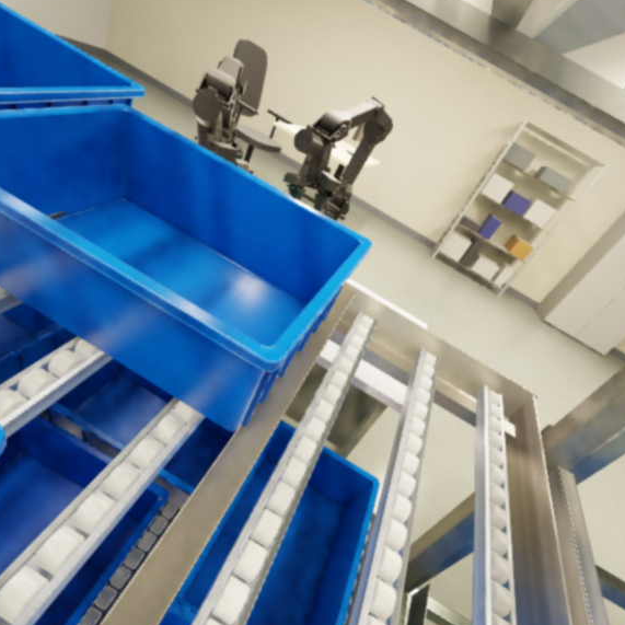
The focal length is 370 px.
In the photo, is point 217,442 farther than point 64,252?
Yes

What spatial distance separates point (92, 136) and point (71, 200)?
0.101 metres

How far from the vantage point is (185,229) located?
649mm

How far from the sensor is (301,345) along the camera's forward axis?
52.9 centimetres

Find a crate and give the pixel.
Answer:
(251, 286)

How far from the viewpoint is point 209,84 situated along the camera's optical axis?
2.796 feet

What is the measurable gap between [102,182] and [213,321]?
44.6 centimetres

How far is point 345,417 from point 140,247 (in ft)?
2.103

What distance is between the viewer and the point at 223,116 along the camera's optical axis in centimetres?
124.1

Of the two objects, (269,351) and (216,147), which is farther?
(216,147)

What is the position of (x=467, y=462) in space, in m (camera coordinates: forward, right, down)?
(1.773, 0.768, 0.742)

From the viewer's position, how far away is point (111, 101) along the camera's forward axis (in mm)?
624

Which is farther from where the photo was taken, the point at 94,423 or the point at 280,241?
the point at 94,423

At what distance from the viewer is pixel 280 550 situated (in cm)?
80.1

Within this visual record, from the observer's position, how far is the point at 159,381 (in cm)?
41.3

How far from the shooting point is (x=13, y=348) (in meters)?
0.678

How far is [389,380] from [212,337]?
1.932ft

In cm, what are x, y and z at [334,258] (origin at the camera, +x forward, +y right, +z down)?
(56.4, 3.4, -8.1)
